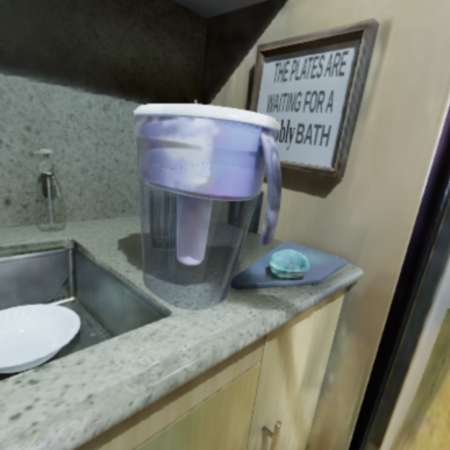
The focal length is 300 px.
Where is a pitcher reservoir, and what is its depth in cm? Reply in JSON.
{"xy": [238, 185], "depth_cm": 34.5}
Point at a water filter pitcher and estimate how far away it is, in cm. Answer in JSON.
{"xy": [202, 225], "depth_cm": 36.1}
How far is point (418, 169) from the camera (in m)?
0.572
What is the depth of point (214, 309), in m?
0.430
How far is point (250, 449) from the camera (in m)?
0.570
